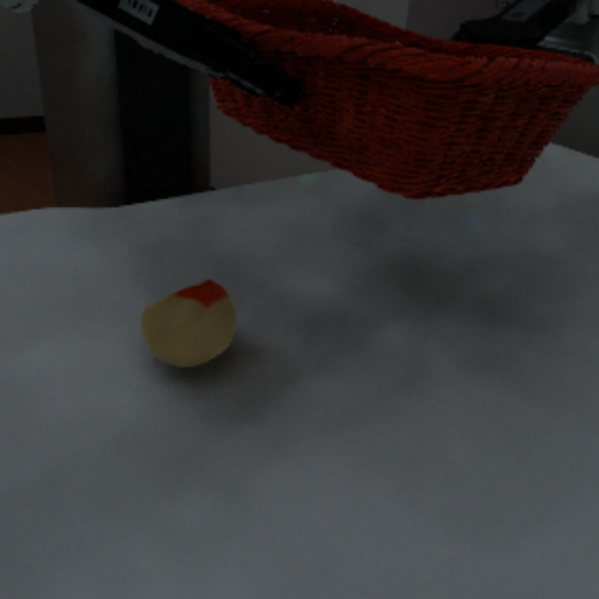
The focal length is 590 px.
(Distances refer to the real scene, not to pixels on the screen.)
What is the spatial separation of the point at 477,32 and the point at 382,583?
44.2cm

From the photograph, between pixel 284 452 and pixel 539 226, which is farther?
pixel 539 226

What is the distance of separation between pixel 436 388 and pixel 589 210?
1.433 feet

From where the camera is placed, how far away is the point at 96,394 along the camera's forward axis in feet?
1.242

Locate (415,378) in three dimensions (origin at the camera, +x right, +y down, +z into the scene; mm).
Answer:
(80, 52, 403)

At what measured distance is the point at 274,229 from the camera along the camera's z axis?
23.24 inches

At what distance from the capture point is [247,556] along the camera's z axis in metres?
0.291

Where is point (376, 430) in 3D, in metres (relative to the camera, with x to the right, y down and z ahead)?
(0.047, 0.076, 0.361)

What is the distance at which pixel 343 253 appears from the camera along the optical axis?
0.553m

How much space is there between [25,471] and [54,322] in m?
0.135

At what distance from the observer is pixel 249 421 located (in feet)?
1.193

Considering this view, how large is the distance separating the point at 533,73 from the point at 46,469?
0.333 meters

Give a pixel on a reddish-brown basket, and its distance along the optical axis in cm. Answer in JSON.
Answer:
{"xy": [405, 86], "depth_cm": 29.5}

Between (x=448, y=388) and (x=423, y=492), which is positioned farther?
(x=448, y=388)

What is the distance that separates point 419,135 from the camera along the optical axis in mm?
310

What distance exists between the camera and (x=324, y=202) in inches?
25.95

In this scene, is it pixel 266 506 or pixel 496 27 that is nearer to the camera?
pixel 266 506

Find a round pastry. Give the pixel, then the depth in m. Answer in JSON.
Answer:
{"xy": [185, 336], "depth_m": 0.372}

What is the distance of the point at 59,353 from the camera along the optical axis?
410 mm
